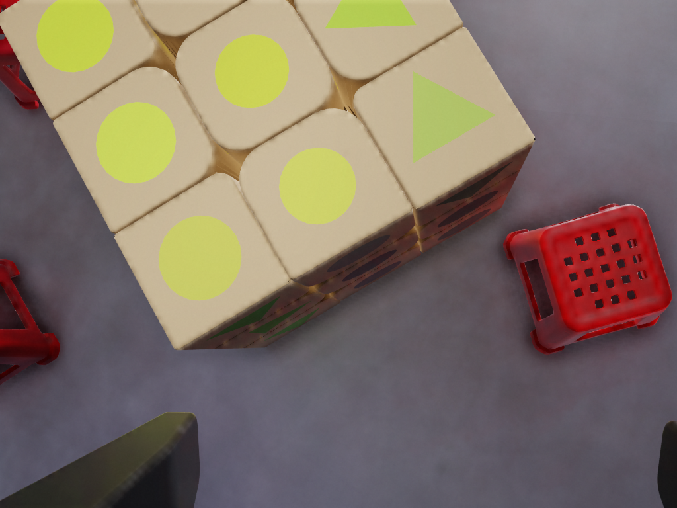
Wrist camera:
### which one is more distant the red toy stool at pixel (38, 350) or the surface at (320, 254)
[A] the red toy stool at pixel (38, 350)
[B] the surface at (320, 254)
A

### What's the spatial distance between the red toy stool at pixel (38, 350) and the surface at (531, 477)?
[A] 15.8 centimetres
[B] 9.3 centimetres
A

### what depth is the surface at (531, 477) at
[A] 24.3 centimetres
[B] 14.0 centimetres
A

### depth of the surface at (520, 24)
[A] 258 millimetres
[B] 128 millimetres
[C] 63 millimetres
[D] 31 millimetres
A

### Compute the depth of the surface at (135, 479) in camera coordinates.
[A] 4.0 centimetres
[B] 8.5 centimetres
B

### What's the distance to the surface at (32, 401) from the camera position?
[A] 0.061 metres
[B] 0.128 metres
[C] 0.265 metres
C

